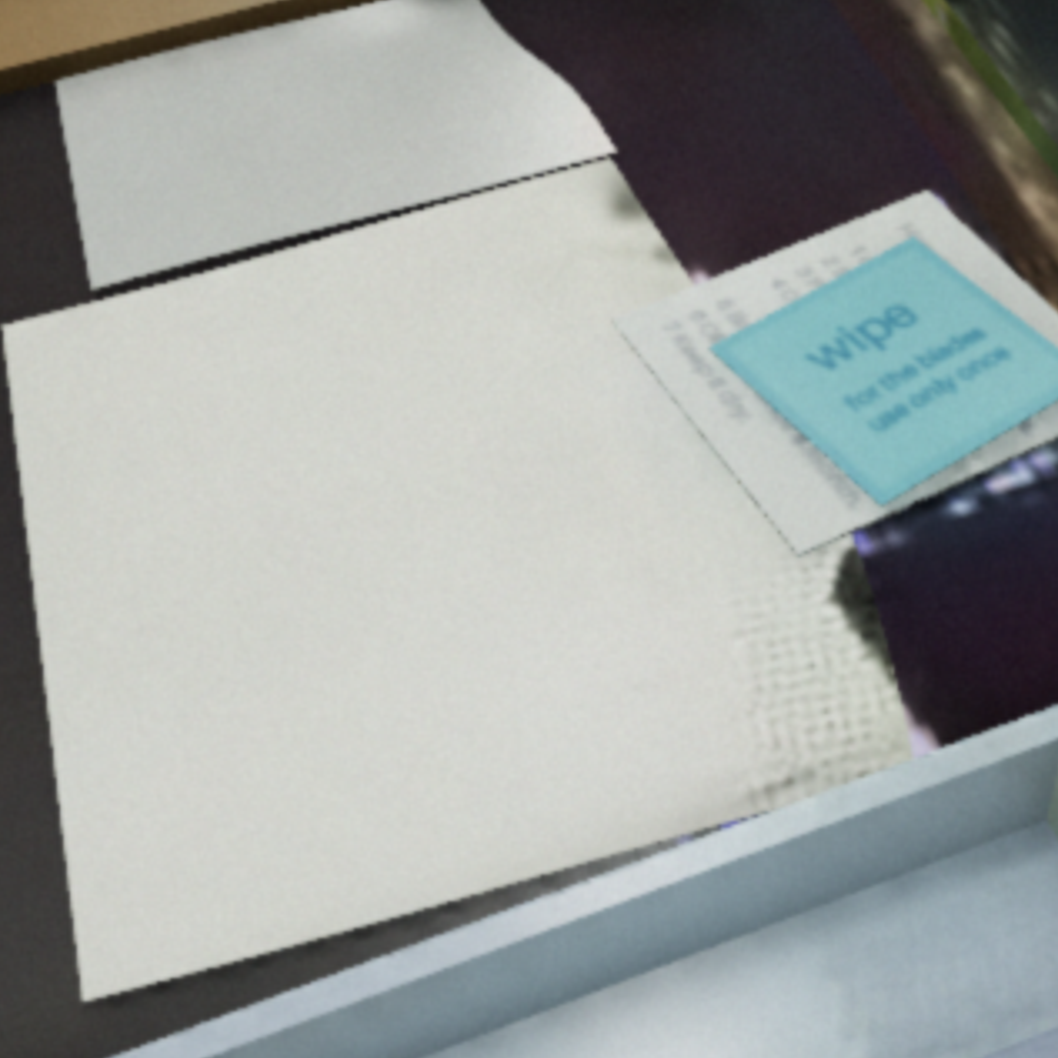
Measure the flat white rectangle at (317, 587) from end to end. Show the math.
Actual size ≈ 13.2 cm
Edges: (43, 664), (731, 473)
Size in pixels = √((731 − 43)² + (664 − 473)²) = 714 px
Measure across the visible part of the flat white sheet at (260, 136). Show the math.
Actual size ≈ 11.4 cm
Edges: (73, 185), (542, 63)
Size in pixels = √((542 − 73)² + (185 − 63)²) = 485 px
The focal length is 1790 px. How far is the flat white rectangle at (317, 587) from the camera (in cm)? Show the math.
Distance from the camera = focal length × actual size / size in pixels = 1790 × 13.2 / 714 = 33.1 cm
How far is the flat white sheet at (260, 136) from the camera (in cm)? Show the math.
Distance from the camera = focal length × actual size / size in pixels = 1790 × 11.4 / 485 = 42.1 cm
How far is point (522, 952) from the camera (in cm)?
26.0
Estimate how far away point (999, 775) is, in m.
0.270
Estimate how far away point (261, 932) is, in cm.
28.7
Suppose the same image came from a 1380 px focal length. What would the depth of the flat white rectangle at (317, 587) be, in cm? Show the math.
Distance from the camera = focal length × actual size / size in pixels = 1380 × 13.2 / 714 = 25.5 cm
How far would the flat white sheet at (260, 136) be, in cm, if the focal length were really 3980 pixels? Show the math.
Distance from the camera = focal length × actual size / size in pixels = 3980 × 11.4 / 485 = 93.6 cm
